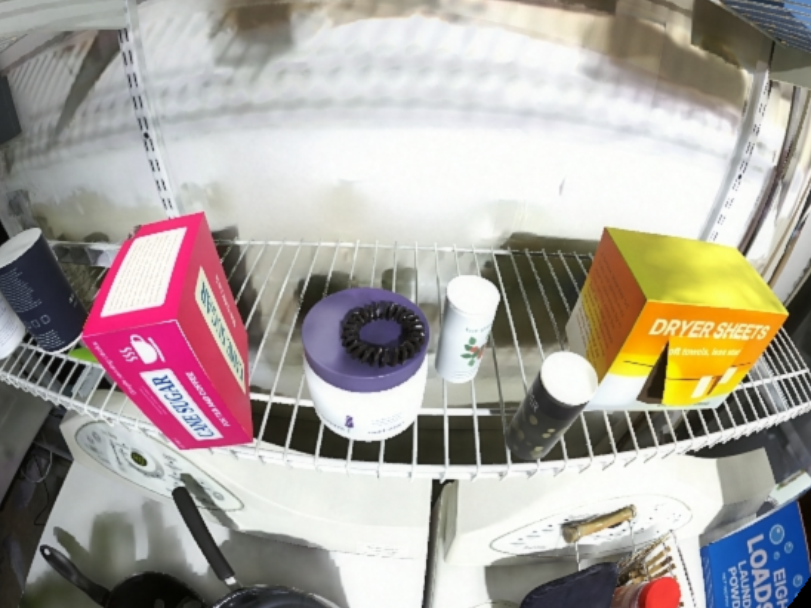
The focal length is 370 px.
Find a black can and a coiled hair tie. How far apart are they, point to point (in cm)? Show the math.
Black can: pixel (532, 426), depth ≈ 21.9 cm
Coiled hair tie: pixel (401, 351), depth ≈ 22.5 cm
Offset across the image ≈ 10.6 cm
Depth offset = 22.5 − 21.9 = 0.6 cm
Distance = √(offset across the image² + depth offset²) = √(10.6² + 0.6²) = 10.6 cm
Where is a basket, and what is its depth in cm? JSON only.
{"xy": [607, 519], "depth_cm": 32.6}
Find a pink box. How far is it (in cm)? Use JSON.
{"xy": [169, 340], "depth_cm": 17.9}
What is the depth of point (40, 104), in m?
0.375
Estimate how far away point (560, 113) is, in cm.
36.2
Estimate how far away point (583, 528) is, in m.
0.327
